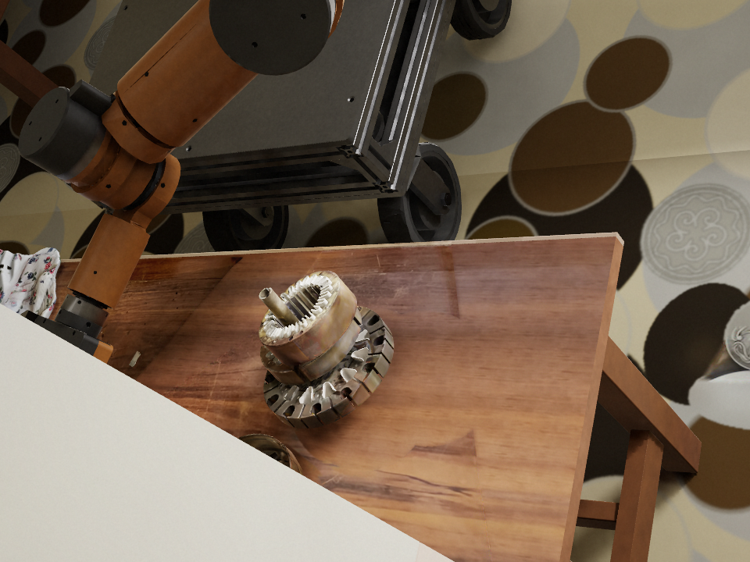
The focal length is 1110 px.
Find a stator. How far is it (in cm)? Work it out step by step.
Position in the image: (307, 346)
Edges: (272, 353), (343, 283)
Size in pixels = √((343 - 272)² + (353 - 283)²) = 100 px
Physical size ≈ 9.2 cm
Distance from the camera = focal length × physical size / size in pixels = 1110 × 9.2 / 100 = 102.1 cm
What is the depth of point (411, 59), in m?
1.48
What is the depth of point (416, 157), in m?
1.55
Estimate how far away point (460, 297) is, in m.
1.06
